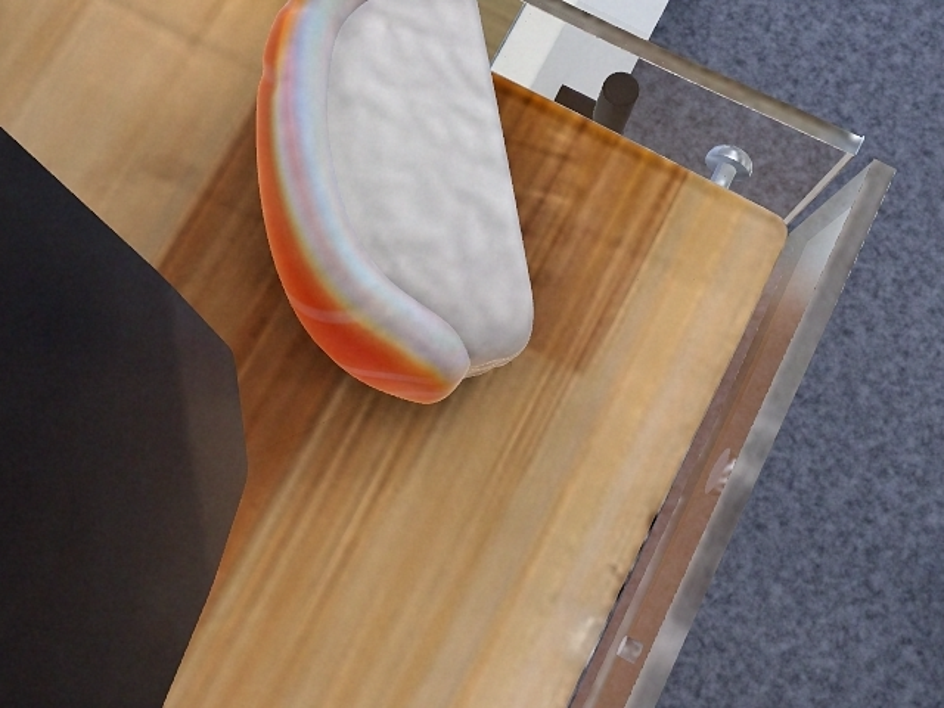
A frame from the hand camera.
(1) Pixel column 651, row 269 or pixel column 351, row 251: which one is nearer the fingertips?
Solution: Pixel column 351, row 251
(2) how should u move the fingers to reach pixel column 313, row 191 (side, height, depth)
Measure in millimeters.
Solution: 30 mm left, then 3 mm up, then 44 mm forward
